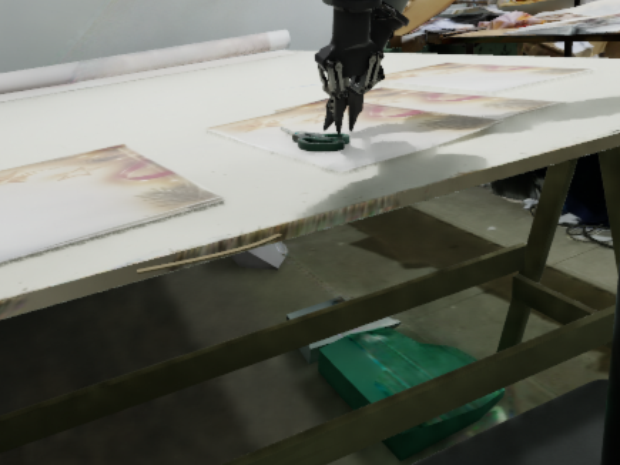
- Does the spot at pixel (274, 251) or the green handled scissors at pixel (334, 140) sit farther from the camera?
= spot at pixel (274, 251)
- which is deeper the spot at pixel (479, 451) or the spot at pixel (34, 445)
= spot at pixel (34, 445)
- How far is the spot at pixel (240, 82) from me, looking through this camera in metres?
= 1.86
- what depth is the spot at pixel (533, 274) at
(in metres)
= 1.37
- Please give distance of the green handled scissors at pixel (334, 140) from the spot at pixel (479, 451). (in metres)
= 0.60
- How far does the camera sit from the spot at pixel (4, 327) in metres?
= 2.22
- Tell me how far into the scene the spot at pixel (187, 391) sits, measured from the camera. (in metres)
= 1.70
